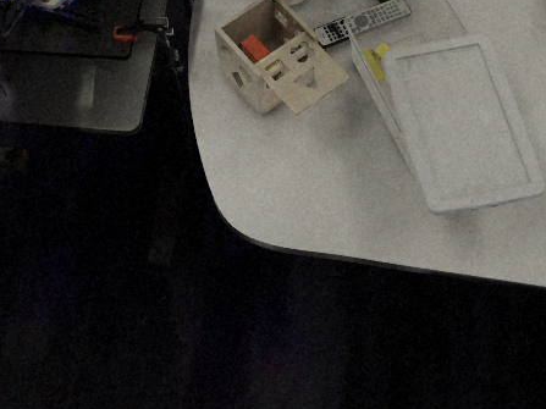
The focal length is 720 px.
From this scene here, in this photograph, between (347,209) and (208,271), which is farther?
(208,271)

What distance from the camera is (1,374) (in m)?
1.97

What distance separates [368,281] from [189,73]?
891 mm

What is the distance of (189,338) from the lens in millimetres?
2007

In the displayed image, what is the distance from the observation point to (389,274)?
2078 mm

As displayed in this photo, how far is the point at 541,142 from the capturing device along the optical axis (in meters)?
1.40

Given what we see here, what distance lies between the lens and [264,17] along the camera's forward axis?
141.2cm

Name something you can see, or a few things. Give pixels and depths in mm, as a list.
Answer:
- white bin lid [481,114]: 1283 mm
- wooden shape sorter cube [232,56]: 1349 mm

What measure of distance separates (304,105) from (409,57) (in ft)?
0.71

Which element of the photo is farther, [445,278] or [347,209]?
[445,278]

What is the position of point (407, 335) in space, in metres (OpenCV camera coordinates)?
(0.368, 0.360, 2.008)

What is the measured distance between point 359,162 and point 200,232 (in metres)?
0.86

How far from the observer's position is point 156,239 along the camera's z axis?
2044 mm

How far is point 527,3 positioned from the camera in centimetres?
152.4

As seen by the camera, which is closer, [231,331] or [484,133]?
[484,133]

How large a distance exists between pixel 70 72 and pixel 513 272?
0.88 m

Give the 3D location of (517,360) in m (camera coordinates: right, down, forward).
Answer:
(0.652, 0.420, 1.979)

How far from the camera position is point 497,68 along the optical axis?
4.306ft
